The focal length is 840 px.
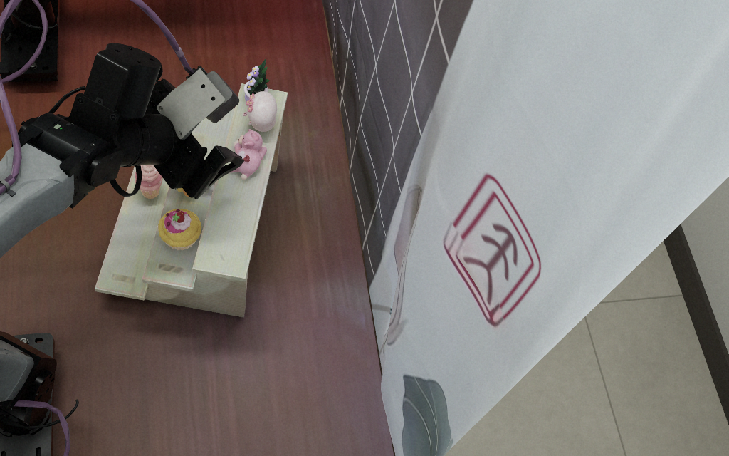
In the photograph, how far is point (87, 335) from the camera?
1.133 m

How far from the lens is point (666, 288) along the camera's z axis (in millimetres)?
2183

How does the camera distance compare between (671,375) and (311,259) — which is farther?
(671,375)

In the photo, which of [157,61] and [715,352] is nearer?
[157,61]

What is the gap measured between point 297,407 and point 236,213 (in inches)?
10.99

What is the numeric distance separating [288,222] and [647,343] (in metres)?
1.210

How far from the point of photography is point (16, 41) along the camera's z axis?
1287 millimetres

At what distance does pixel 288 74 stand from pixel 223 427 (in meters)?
0.598

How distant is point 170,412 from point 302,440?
178mm

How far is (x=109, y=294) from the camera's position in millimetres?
1165

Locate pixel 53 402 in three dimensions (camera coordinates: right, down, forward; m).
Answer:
(-0.403, 0.226, 1.085)

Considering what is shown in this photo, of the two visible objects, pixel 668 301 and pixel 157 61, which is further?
pixel 668 301

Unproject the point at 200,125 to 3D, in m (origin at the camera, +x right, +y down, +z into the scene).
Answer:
(-0.234, -0.147, 1.191)

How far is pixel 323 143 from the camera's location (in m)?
1.340

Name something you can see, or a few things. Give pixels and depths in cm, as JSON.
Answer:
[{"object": "yellow toy", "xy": [186, 222], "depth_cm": 106.0}]

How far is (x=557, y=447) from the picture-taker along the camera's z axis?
193.3cm

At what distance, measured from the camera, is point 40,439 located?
101.6cm

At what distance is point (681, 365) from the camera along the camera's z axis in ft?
6.833
